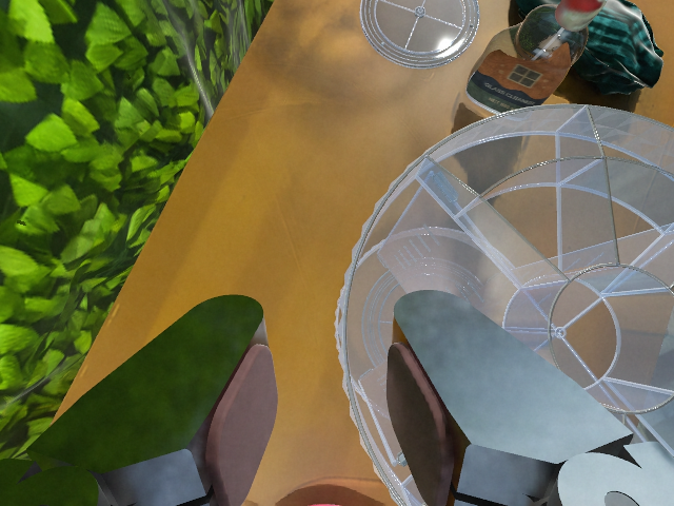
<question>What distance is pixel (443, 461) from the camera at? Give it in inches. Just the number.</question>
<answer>2.9</answer>
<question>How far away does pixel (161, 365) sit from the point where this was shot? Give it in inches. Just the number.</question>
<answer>3.4</answer>
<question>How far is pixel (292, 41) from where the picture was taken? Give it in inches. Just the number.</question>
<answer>21.3</answer>
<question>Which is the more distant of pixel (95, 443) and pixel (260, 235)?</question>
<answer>pixel (260, 235)</answer>
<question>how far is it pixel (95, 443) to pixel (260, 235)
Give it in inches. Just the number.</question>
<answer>17.0</answer>
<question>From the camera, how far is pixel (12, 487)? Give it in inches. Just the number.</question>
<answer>2.5</answer>
